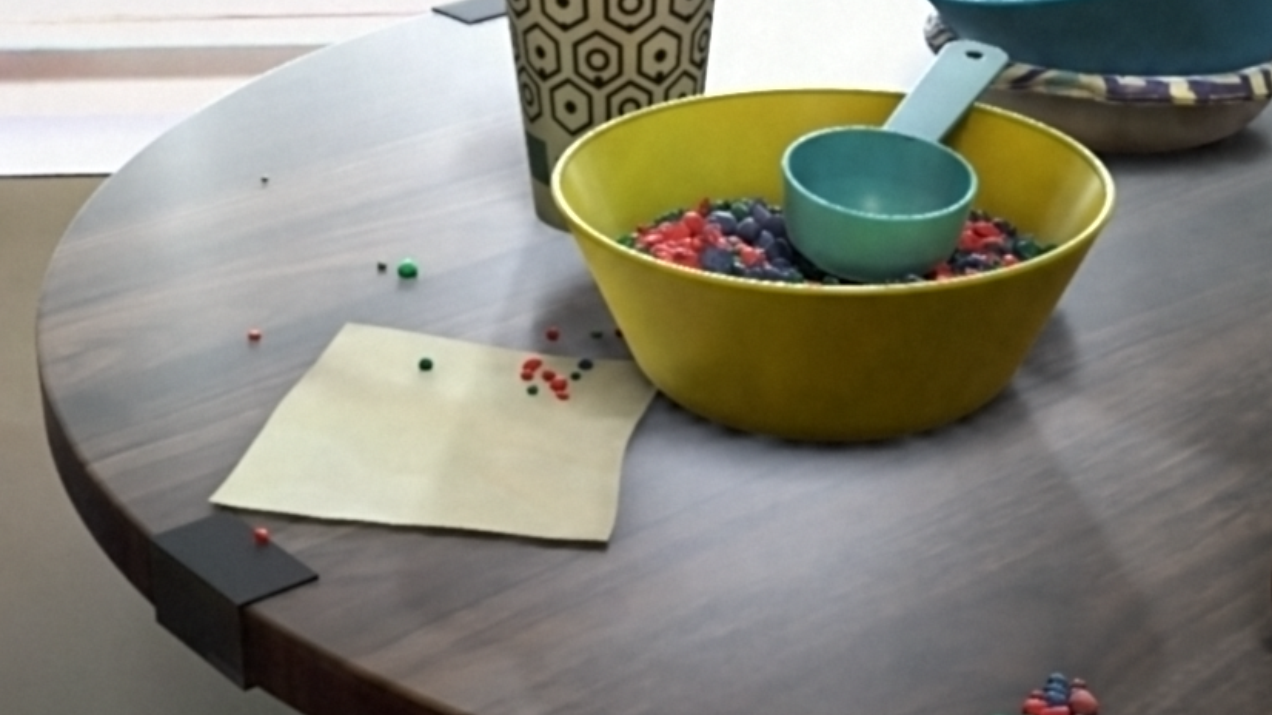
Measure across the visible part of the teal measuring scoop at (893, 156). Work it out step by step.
Actual span ≈ 5.6 cm
Edge pixels: (810, 135), (976, 177)
Span in the image = √((976 - 810)² + (177 - 135)²) = 171 px
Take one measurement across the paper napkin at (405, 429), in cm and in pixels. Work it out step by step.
Actual span ≈ 11.4 cm
Edge pixels: (274, 412), (621, 457)
Span in the image = √((621 - 274)² + (457 - 412)²) = 350 px
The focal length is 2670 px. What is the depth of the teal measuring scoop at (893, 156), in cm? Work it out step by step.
Distance = focal length · actual span / span in the image = 2670 · 5.6 / 171 = 87.4 cm
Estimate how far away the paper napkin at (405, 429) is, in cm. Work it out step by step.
Distance = focal length · actual span / span in the image = 2670 · 11.4 / 350 = 87.0 cm
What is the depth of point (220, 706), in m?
1.837
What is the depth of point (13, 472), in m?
1.758
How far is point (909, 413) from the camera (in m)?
0.809
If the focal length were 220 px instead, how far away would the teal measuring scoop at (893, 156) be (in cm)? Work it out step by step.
Distance = focal length · actual span / span in the image = 220 · 5.6 / 171 = 7.2 cm
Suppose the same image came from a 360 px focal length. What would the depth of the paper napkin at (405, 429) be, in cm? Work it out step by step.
Distance = focal length · actual span / span in the image = 360 · 11.4 / 350 = 11.7 cm
